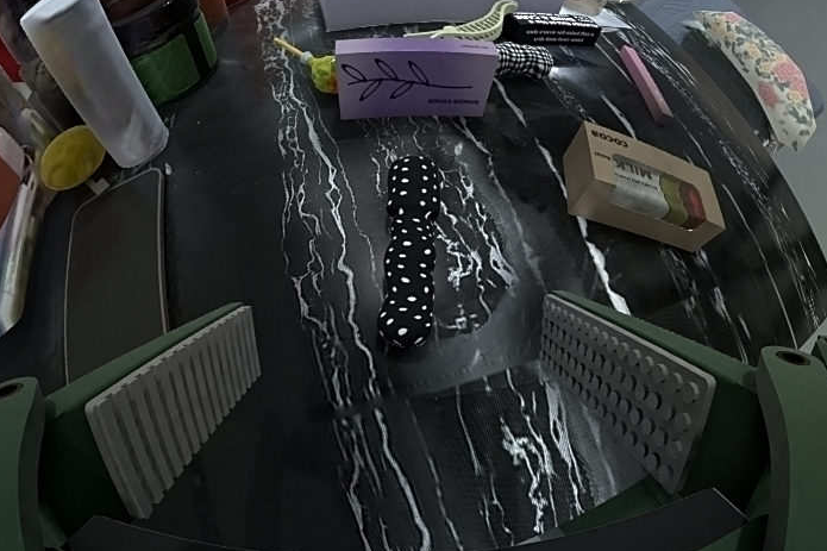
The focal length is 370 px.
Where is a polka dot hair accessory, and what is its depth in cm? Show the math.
Position in the image: (413, 277)
Opposite edges: (386, 249), (436, 253)
Size in pixels = √((436 - 386)² + (253 - 249)²) = 50 px
Real size ≈ 2.2 cm
Depth = focal length · real size / size in pixels = 370 · 2.2 / 50 = 16.3 cm
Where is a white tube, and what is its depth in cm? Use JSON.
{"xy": [98, 77], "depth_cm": 11.7}
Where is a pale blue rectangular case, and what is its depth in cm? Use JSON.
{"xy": [7, 258], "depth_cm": 12.1}
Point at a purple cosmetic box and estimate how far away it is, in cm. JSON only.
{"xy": [373, 81], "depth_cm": 17.8}
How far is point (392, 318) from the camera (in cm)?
14.6
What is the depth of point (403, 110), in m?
0.202
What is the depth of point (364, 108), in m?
0.197
